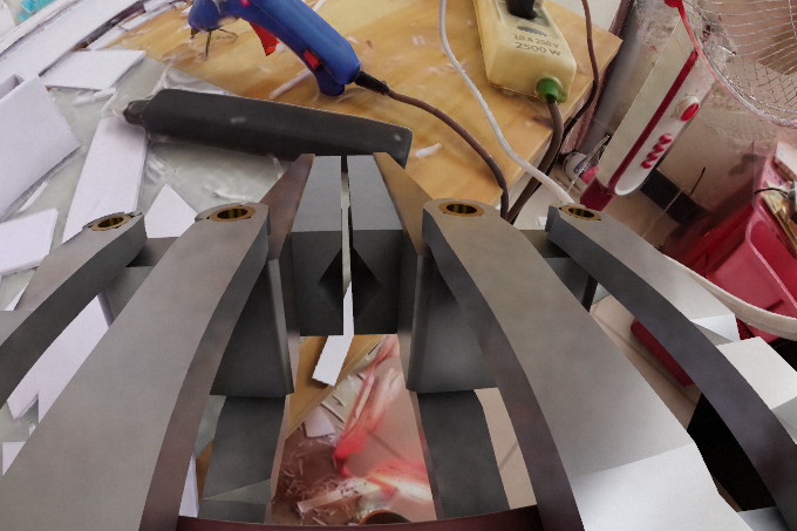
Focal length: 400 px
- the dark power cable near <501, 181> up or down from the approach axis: down
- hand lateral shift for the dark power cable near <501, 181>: 0.077 m right
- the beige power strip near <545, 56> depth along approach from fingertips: 0.112 m
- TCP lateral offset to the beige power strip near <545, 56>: 0.119 m right
